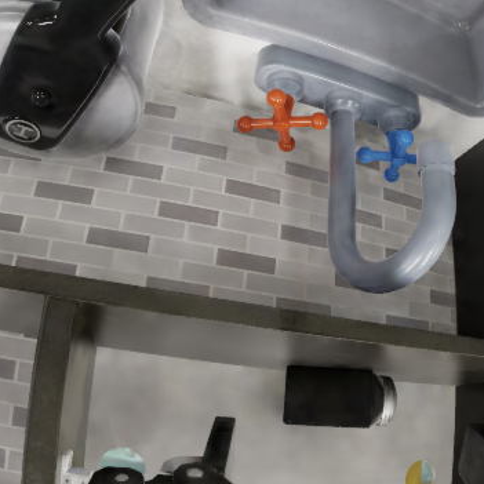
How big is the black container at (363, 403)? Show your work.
Real size ≈ 6.7 cm
Edge pixels: (284, 394), (397, 400)
Size in pixels = √((397 - 284)² + (400 - 394)²) = 113 px
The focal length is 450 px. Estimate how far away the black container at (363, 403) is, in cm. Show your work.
Distance = focal length · real size / size in pixels = 450 · 6.7 / 113 = 26.7 cm
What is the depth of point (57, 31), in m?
0.15
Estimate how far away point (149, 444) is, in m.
0.26
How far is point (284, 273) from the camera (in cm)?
31.9
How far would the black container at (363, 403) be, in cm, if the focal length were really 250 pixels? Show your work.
Distance = focal length · real size / size in pixels = 250 · 6.7 / 113 = 14.8 cm
